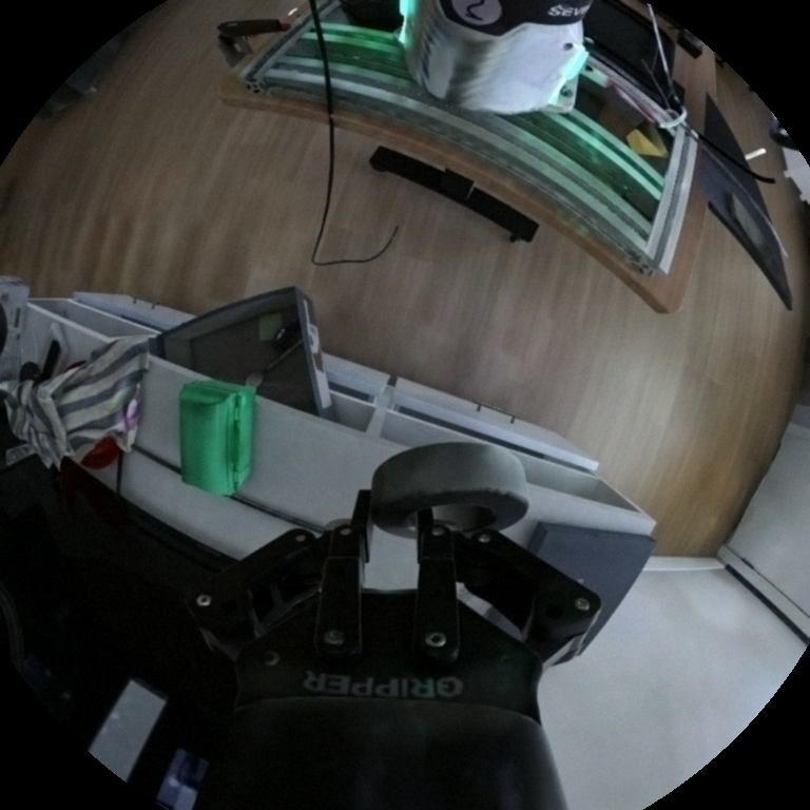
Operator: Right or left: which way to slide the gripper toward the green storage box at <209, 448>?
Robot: left
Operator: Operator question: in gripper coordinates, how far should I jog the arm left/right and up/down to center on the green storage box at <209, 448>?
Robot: left: 22.3 cm, down: 3.2 cm
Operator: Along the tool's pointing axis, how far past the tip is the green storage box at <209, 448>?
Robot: 15.7 cm
